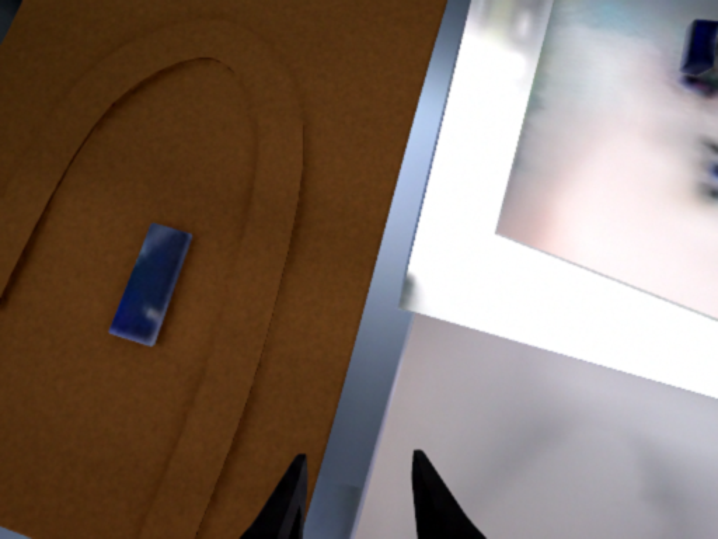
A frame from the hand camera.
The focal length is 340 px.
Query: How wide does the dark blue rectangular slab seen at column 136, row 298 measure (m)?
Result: 0.023 metres
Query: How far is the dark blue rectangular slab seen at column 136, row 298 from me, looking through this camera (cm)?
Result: Around 17.0 centimetres.
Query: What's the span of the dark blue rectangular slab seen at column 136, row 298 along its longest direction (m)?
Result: That's around 0.058 metres.
